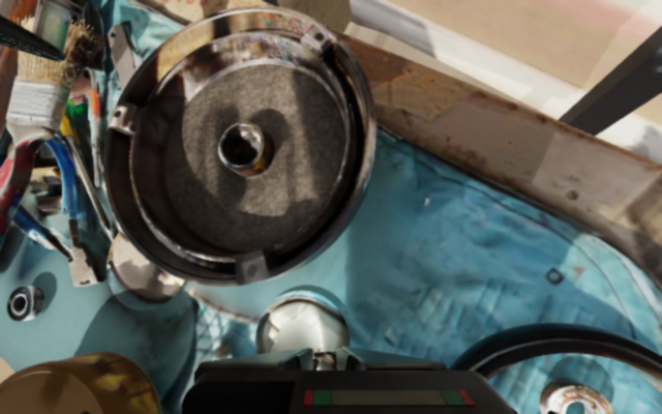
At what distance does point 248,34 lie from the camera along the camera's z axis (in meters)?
0.223

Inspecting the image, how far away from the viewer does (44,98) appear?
0.264 meters

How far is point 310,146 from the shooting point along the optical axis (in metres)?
0.228

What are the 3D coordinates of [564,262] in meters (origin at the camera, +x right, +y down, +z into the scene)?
(0.146, 0.035, 0.200)

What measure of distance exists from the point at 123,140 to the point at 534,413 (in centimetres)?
32.4

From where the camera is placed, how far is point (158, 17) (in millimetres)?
303

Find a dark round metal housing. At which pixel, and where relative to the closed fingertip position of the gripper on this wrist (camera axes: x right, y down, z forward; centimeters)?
[262, 117], offset (-5.0, -14.2, 9.2)

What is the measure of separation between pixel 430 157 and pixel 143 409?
0.263 meters

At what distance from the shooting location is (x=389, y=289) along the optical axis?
219 millimetres

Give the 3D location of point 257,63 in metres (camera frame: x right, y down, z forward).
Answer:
(-0.057, -0.111, 0.249)

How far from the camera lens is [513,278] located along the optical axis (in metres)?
0.204

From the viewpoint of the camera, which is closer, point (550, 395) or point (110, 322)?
point (550, 395)

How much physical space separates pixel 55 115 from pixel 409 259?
0.307 metres

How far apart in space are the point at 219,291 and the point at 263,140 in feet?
0.390

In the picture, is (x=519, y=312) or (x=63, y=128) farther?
(x=63, y=128)

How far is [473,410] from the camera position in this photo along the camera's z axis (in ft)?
0.199

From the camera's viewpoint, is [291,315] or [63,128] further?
[63,128]

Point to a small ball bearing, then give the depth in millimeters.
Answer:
(18, 308), 266 millimeters

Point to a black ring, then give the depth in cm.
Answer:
(493, 358), 18.1 cm

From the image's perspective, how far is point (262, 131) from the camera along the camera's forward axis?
22.0 cm
